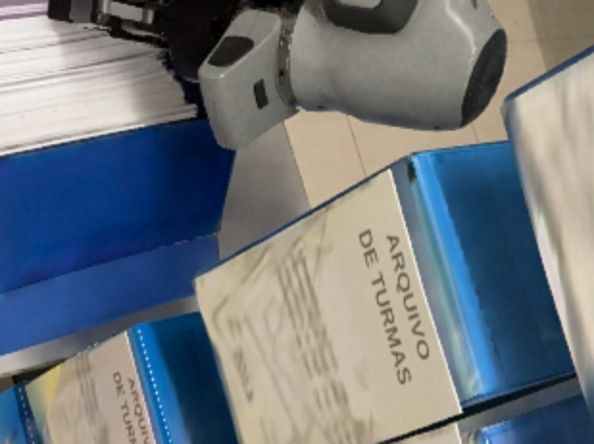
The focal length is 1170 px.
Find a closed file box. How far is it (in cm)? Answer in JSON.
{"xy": [335, 298], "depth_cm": 62.8}
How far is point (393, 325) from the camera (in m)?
0.588
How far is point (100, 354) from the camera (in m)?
0.888
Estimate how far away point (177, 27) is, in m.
0.816
